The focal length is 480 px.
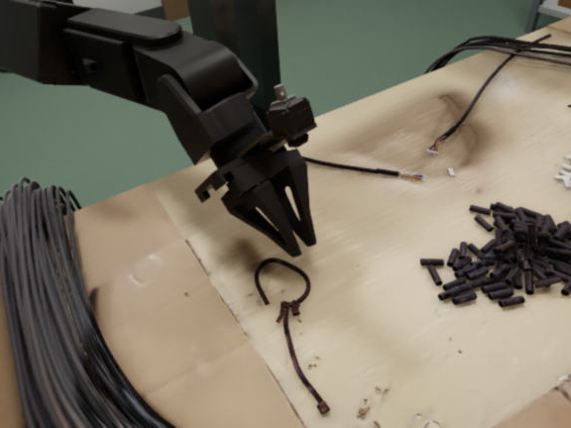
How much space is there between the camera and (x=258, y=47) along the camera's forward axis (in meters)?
0.904

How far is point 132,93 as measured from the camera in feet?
1.580

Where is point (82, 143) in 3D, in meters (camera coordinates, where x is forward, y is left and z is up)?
(2.056, 0.900, 0.315)

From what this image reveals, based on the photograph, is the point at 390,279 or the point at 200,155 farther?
the point at 390,279

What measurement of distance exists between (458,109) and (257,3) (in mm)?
408

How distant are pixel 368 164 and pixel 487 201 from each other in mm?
138

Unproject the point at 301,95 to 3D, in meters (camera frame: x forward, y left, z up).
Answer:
(2.243, -0.074, 0.554)

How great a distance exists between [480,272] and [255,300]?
0.207 metres

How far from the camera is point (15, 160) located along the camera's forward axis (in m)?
1.990

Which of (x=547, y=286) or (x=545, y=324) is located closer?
(x=545, y=324)

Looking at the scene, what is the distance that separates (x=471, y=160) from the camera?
58.6 centimetres

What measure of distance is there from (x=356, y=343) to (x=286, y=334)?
0.193 feet

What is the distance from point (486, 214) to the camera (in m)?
0.513

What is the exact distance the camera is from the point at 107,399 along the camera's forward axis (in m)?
0.336

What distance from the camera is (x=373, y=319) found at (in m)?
0.426

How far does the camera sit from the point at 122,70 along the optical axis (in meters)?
0.469

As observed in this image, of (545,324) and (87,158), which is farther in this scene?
(87,158)
